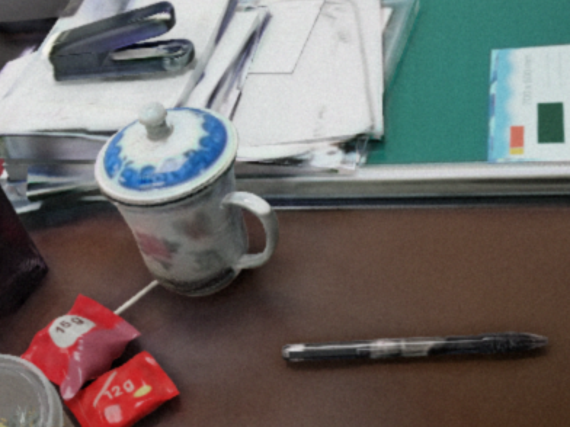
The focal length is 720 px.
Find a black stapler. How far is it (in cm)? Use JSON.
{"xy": [90, 41], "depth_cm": 54.5}
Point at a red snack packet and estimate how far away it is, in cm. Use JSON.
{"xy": [146, 394], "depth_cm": 41.9}
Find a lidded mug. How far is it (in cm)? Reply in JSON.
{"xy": [170, 151], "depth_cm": 40.7}
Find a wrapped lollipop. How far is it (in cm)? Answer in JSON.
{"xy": [77, 342], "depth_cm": 44.0}
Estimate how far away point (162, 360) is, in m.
0.45
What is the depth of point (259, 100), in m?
0.56
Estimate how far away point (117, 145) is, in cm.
42.6
